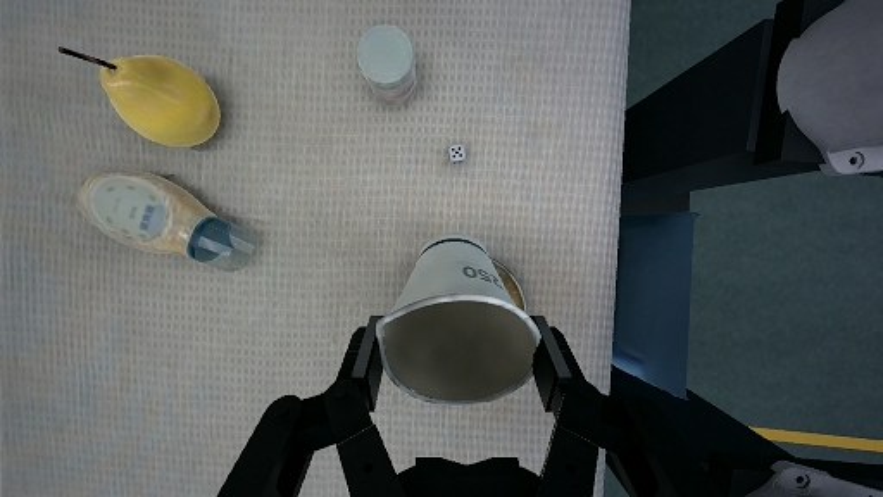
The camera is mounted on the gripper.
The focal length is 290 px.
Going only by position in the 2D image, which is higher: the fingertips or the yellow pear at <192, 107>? The yellow pear at <192, 107>.
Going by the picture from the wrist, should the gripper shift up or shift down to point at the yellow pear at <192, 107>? Up.
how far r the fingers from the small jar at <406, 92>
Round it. 25 cm.
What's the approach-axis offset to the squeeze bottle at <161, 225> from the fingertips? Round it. 14 cm.
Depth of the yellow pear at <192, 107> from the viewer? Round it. 26 cm.
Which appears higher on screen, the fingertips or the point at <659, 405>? The fingertips.
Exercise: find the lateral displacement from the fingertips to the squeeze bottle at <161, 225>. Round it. Left by 28 cm.
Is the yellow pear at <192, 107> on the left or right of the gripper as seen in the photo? Left.
